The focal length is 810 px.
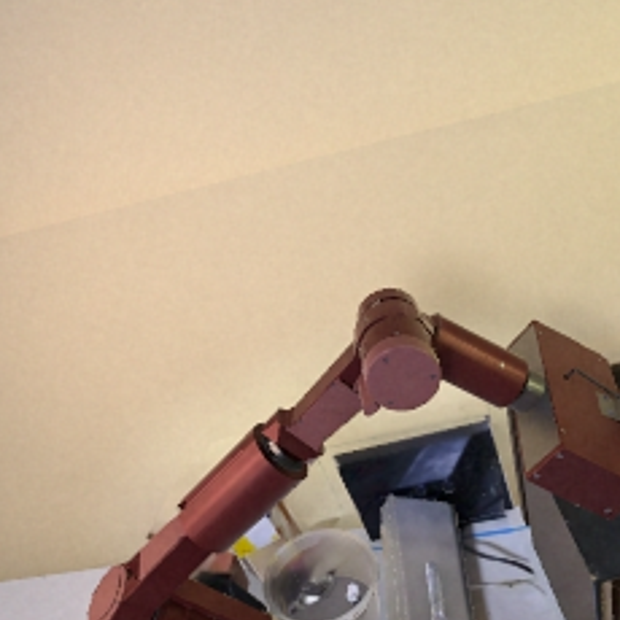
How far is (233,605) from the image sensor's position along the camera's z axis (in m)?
0.763

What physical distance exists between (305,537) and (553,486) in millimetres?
506

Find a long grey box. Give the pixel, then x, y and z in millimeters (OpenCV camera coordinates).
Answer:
[411,537], at (126, 289, 1022)

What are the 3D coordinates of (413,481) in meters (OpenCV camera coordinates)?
(0.136, 0.230, 1.081)

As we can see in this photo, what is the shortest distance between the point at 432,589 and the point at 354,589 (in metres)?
0.129

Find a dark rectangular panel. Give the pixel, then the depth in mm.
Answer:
(429, 462), 1064 mm

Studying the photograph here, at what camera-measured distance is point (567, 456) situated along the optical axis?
615 mm

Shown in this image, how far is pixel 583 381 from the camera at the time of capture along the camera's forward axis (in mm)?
702

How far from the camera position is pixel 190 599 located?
727mm

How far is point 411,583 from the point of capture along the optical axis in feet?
3.167

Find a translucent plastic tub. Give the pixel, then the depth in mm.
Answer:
(322, 548), 1081 mm

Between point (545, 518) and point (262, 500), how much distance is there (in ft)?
1.296

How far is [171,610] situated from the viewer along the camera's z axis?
2.385 ft

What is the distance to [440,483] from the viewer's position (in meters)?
1.087

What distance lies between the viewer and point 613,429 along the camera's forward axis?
0.667 m

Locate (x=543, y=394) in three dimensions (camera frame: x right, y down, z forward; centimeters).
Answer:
(18.8, 7.1, 66.8)
